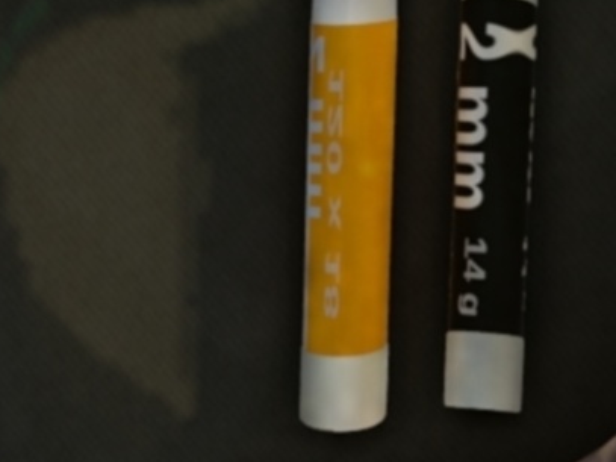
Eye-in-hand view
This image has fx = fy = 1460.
The point at <321, 156> sits 311 mm from the camera.
Relative to the camera, the orange marker at <348, 255> sits at a depth of 311 mm.
The camera is separated from the point at <563, 320> by 326 mm.
distance from the orange marker at <348, 255> to the point at <37, 46> is roughly 83 mm
